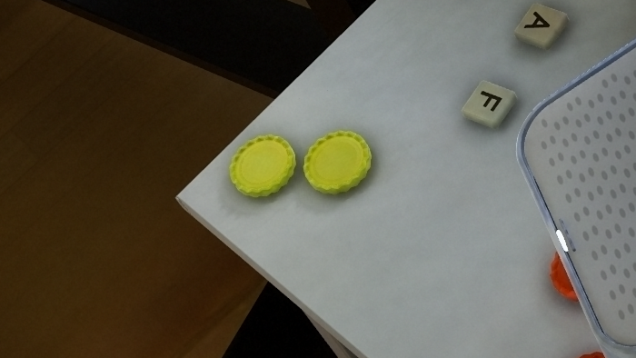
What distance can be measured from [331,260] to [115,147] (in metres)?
0.96

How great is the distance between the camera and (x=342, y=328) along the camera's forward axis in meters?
0.84

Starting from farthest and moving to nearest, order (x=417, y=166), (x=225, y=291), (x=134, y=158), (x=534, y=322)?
(x=134, y=158) → (x=225, y=291) → (x=417, y=166) → (x=534, y=322)

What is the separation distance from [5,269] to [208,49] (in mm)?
296

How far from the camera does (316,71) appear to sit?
923mm

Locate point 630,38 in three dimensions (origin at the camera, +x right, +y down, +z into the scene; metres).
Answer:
(0.141, -0.063, 0.867)

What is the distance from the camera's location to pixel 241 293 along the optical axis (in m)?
1.65

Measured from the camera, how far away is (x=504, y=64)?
34.81 inches

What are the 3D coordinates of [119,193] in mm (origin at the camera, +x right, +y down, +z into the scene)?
(-183, 13, 1762)

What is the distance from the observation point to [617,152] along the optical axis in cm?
59.7

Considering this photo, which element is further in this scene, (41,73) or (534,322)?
(41,73)

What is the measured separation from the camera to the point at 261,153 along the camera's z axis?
90.1 cm

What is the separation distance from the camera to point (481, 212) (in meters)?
0.84

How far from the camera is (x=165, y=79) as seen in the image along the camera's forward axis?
5.967 feet

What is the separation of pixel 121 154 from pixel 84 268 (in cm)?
12.3

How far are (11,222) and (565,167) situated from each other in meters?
1.24
